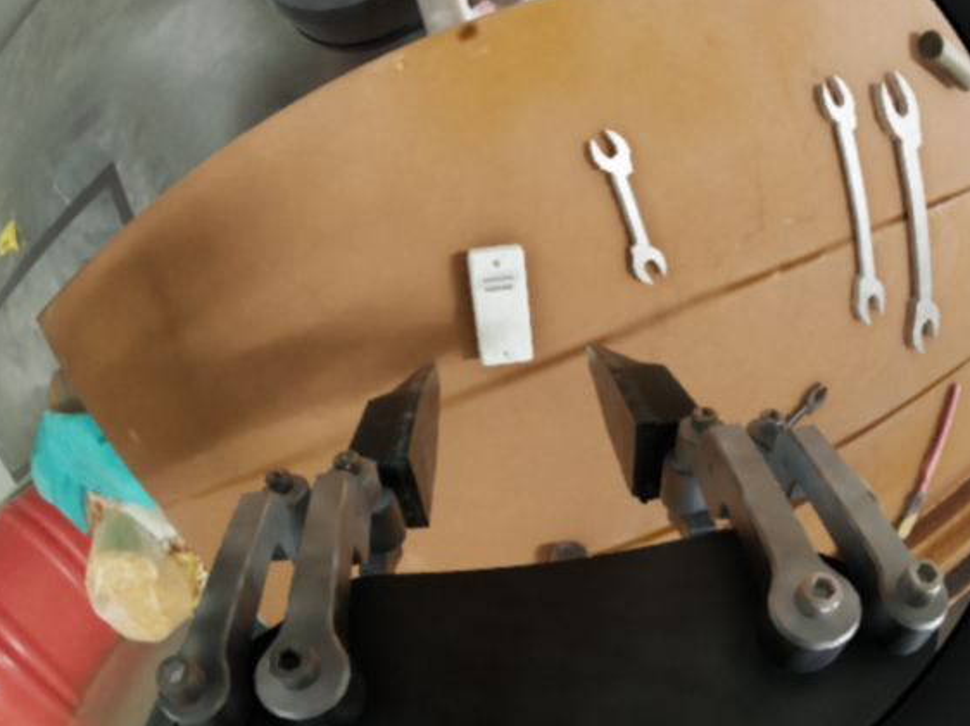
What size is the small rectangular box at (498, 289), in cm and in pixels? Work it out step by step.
Physical span ≈ 4.8 cm
Edge pixels: (494, 247), (507, 363)
Span in the image = √((507 − 494)² + (363 − 247)²) = 117 px
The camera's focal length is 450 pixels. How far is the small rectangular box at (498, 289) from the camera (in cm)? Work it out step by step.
Distance = focal length × physical span / span in the image = 450 × 4.8 / 117 = 18.5 cm
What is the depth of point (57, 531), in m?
0.393
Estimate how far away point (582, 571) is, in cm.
5.1
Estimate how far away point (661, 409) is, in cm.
8.7
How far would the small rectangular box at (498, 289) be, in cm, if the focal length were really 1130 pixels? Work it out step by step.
Distance = focal length × physical span / span in the image = 1130 × 4.8 / 117 = 46.4 cm
